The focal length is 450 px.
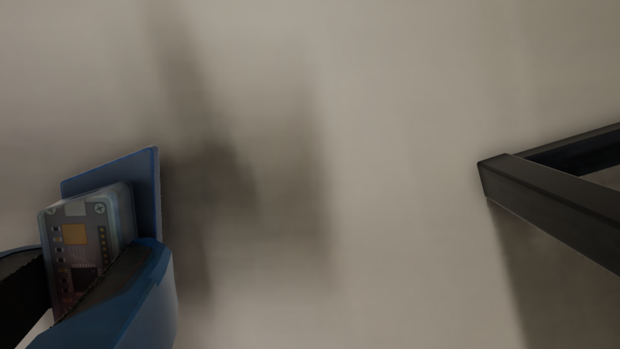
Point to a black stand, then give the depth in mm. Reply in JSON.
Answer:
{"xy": [593, 224], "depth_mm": 128}

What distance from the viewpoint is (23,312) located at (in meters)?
0.162

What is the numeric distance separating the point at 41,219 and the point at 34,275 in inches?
0.84

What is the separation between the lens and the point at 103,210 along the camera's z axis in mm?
166

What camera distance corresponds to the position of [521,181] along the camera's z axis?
0.169 meters

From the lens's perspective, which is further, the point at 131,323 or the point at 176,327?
the point at 176,327

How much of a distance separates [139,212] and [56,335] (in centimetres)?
7.5

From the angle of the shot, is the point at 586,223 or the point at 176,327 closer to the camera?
the point at 586,223

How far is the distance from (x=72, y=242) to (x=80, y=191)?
0.90 inches

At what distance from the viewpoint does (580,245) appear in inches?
5.48

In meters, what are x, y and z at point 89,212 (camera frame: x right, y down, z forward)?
(-0.080, 0.014, 0.166)

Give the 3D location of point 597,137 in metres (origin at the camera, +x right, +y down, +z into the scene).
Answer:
(0.125, -0.016, 0.197)

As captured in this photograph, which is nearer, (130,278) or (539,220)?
(130,278)

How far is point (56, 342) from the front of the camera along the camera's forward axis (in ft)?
0.359

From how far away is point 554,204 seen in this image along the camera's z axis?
14.8 cm

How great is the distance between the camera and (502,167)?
7.54 inches

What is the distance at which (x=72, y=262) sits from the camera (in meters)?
0.170

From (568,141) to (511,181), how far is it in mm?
49
